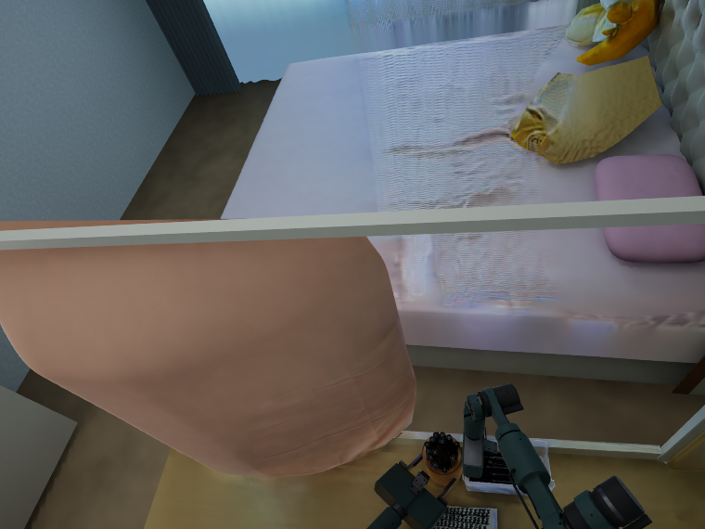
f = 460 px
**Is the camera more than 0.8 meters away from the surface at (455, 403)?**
Yep

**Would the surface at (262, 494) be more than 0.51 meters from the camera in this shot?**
Yep

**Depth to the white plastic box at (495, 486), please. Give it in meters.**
1.10 meters

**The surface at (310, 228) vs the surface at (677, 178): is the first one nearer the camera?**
Yep

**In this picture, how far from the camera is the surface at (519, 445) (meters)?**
0.83 meters

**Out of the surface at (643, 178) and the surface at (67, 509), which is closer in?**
The surface at (643, 178)

